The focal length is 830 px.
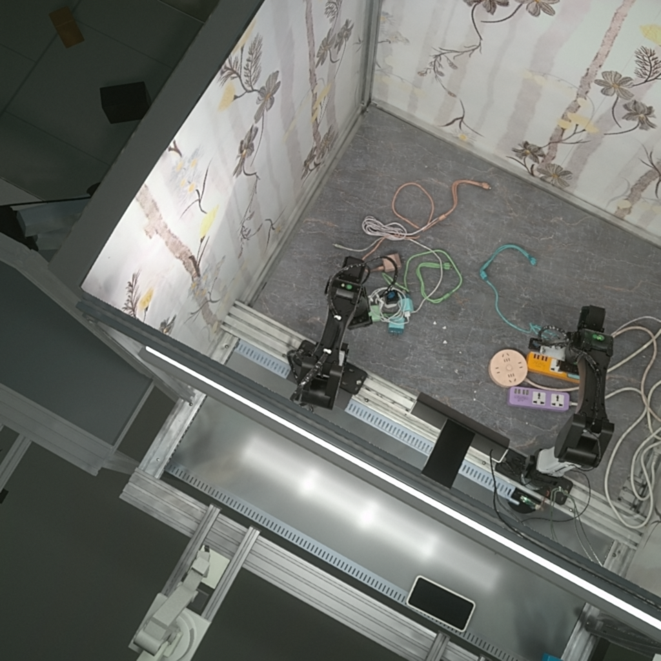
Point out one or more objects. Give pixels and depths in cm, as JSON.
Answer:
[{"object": "pink round power strip", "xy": [505, 365], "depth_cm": 224.8}, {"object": "purple power strip", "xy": [539, 396], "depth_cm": 223.7}, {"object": "phone", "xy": [457, 608], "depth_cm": 211.3}, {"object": "white power strip cord", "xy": [618, 516], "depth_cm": 217.8}]

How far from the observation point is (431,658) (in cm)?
207.4

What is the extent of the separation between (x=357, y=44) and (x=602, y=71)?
629mm

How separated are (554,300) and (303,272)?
2.325 ft

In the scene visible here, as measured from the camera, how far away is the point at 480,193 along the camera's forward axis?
2.394 meters

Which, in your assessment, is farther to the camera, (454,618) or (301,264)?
(301,264)

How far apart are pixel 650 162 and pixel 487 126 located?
18.05 inches

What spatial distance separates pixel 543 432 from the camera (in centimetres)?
223.7

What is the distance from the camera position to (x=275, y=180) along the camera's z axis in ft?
6.888

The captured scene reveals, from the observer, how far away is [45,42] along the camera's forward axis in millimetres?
2495

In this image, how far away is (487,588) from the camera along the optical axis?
2.136 metres

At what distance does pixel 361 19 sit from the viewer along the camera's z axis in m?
2.063

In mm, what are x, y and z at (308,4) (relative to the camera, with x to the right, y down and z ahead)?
(-44, -658, 1678)

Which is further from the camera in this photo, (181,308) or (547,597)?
(547,597)

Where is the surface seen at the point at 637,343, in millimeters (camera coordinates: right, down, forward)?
(848, 37, 2296)

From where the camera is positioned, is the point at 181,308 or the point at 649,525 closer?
the point at 181,308

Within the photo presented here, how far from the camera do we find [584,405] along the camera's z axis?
1.799 m

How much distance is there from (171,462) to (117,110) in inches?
39.64
